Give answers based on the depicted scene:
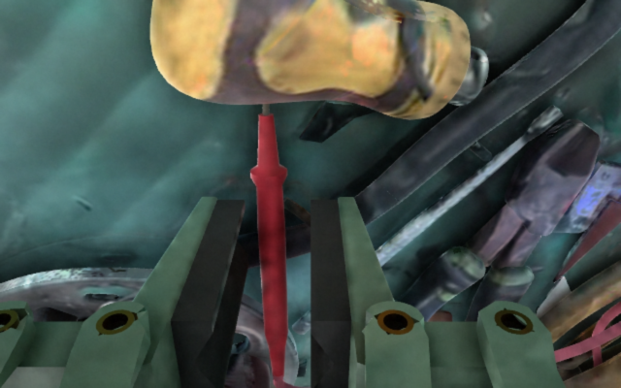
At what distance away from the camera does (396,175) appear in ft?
0.45

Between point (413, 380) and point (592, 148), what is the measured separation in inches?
4.27

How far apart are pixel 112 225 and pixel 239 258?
0.04 m

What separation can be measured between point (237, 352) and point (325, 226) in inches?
3.01

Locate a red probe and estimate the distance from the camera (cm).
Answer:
[277, 315], 14.5 cm

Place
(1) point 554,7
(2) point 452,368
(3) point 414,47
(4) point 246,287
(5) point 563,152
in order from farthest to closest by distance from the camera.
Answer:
(4) point 246,287 → (5) point 563,152 → (1) point 554,7 → (3) point 414,47 → (2) point 452,368

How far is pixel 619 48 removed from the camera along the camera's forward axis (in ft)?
0.42

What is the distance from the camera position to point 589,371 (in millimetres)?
209

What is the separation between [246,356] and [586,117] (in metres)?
0.14

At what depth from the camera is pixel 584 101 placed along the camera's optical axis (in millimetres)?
138

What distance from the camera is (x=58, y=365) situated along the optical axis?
0.250 feet

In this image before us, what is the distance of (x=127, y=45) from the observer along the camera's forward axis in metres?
0.11

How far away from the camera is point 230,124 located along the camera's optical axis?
0.13 metres

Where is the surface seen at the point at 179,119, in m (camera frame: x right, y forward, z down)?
(-0.034, 0.124, -0.019)

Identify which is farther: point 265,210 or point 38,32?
point 265,210

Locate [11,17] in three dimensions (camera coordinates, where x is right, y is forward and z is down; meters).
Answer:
(-0.065, 0.104, -0.038)

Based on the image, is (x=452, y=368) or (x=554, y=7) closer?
(x=452, y=368)

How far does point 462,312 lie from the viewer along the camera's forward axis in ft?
0.64
